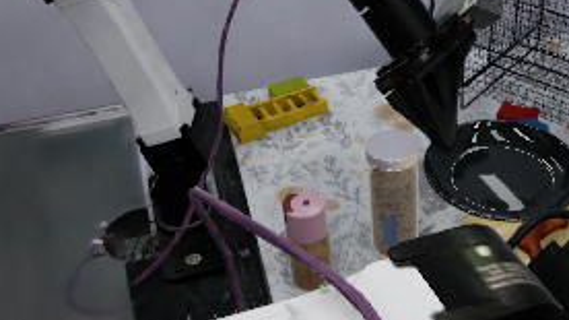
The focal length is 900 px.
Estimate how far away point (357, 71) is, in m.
1.368
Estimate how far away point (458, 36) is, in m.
0.891
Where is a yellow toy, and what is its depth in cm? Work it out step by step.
Location: (238, 116)
Endpoints: (228, 125), (317, 91)
Size in the image = sqrt((317 - 228)^2 + (125 - 91)^2) = 95 px
Physical size ≈ 14.0 cm
Depth = focal length * physical size / size in the image = 900 * 14.0 / 95 = 132.6 cm
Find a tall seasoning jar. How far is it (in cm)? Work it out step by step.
Location: (386, 190)
Endpoints: (371, 211), (418, 209)
Size in the image = sqrt((418 - 371)^2 + (211 - 209)^2) = 47 px
Physical size ≈ 5.3 cm
Depth = focal length * physical size / size in the image = 900 * 5.3 / 47 = 101.5 cm
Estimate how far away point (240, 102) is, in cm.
131.0
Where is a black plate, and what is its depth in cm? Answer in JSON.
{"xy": [524, 168], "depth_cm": 88.3}
